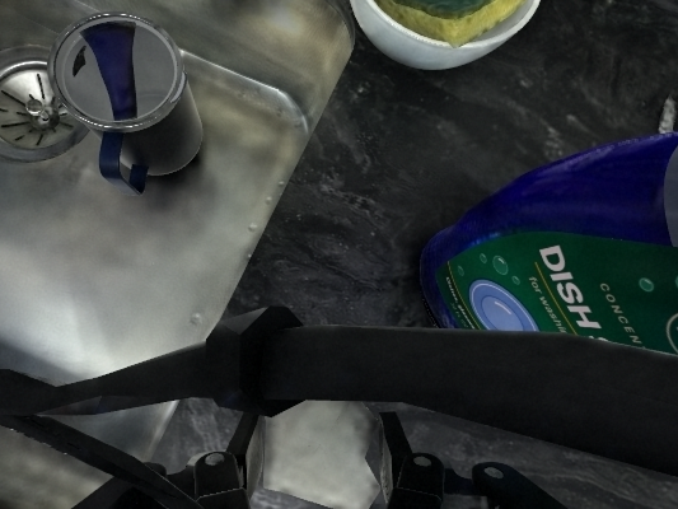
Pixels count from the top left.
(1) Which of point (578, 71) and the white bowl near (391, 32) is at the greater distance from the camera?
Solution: point (578, 71)
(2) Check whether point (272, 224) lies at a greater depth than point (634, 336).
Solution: yep
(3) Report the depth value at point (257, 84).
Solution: ~399 mm
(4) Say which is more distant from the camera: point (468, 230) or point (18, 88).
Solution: point (18, 88)
